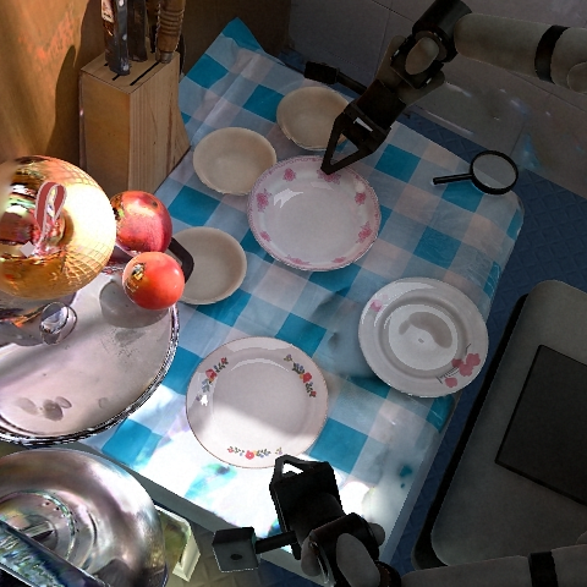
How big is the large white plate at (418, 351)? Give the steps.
Physical size ~ 17.5 cm
Opposite edges: (358, 337), (487, 337)
Size in the image = 487 - 358 = 129 px
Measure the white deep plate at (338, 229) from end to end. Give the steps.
Physical size ~ 17.7 cm
Opposite edges: (247, 213), (380, 213)
Size in the image = 380 - 247 = 133 px
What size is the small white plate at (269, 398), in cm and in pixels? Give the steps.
Physical size ~ 17.1 cm
Opposite edges: (186, 402), (327, 402)
Size in the image = 327 - 186 = 141 px
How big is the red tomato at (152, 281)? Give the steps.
Physical size ~ 6.8 cm
Opposite edges: (122, 281), (184, 281)
Size in the image = 184 - 122 = 62 px
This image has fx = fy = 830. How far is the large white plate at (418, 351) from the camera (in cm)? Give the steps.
Depth = focal length * physical size / size in the image = 830 * 17.5 / 129 = 112.6 cm
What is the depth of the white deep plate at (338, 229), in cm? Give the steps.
Depth = focal length * physical size / size in the image = 830 * 17.7 / 133 = 110.5 cm
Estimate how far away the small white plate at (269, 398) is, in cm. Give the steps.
Depth = focal length * physical size / size in the image = 830 * 17.1 / 141 = 100.7 cm
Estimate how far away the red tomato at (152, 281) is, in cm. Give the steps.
Depth = focal length * physical size / size in the image = 830 * 6.8 / 62 = 91.0 cm
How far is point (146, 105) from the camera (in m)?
1.015
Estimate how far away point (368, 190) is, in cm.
114.6
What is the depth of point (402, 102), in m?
1.106
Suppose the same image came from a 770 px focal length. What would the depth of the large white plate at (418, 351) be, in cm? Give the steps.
Depth = focal length * physical size / size in the image = 770 * 17.5 / 129 = 104.5 cm
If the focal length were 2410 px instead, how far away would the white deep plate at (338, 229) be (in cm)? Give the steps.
Depth = focal length * physical size / size in the image = 2410 * 17.7 / 133 = 320.7 cm
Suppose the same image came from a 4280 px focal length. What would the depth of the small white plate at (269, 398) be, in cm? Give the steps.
Depth = focal length * physical size / size in the image = 4280 * 17.1 / 141 = 519.1 cm
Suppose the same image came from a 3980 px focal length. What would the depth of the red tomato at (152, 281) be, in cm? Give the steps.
Depth = focal length * physical size / size in the image = 3980 * 6.8 / 62 = 436.5 cm
